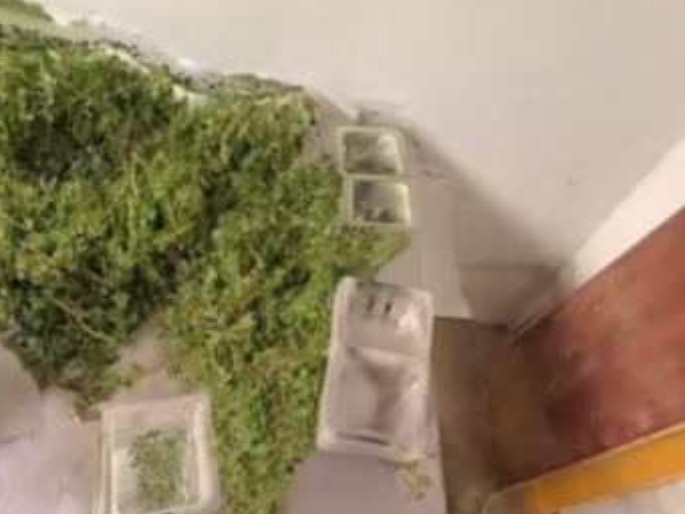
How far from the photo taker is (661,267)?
3.680 ft

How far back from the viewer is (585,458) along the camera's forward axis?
4.006 ft

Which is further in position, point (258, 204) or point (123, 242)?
point (258, 204)

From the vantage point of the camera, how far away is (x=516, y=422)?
149.6 centimetres

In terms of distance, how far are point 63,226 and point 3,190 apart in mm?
98

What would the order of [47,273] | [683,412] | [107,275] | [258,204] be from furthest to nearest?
[683,412] > [258,204] > [107,275] > [47,273]

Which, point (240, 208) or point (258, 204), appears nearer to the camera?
point (240, 208)

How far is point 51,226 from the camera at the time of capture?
704 mm

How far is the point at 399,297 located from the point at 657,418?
27.10 inches

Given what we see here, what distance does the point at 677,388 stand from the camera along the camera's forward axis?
1029 millimetres

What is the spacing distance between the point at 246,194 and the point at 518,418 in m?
1.063

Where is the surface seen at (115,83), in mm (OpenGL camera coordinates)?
(-358, 267, -838)

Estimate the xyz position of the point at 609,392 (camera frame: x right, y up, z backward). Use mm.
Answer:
(608, -315, -1188)

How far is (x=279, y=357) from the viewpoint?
76.7 centimetres

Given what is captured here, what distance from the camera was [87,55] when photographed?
2.755 ft

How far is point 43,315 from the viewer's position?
710 mm

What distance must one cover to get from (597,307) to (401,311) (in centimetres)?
72.1

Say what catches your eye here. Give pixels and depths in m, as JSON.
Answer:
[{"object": "clear plastic container", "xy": [172, 480], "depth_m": 0.507}]
